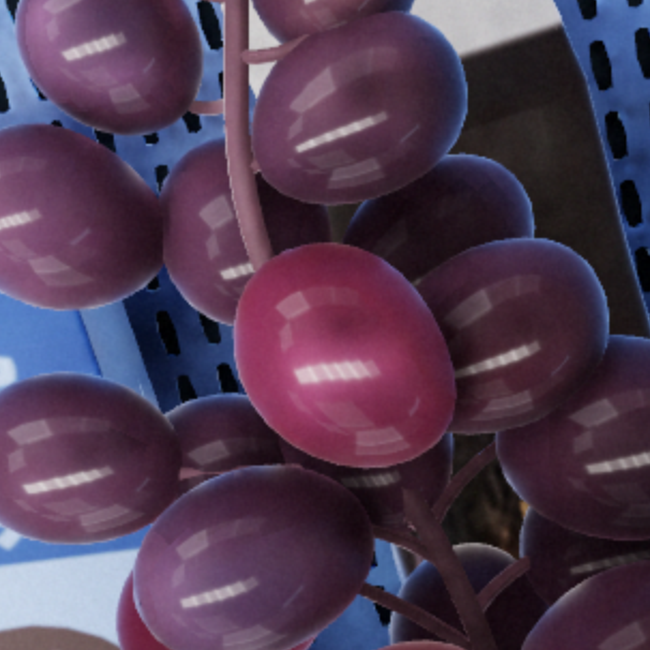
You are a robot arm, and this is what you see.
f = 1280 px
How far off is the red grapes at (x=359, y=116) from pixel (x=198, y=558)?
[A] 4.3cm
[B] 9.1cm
A
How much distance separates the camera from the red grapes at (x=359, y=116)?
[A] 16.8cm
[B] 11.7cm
B
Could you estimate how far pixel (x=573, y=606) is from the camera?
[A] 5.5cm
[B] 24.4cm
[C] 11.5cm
C
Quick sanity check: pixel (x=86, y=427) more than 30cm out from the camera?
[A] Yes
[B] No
B
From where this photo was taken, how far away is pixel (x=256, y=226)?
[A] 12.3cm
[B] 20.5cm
A
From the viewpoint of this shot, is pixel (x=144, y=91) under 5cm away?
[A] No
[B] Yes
A
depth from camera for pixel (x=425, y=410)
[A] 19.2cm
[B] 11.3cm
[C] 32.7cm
B
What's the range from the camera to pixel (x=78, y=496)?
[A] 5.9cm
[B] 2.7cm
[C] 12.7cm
C
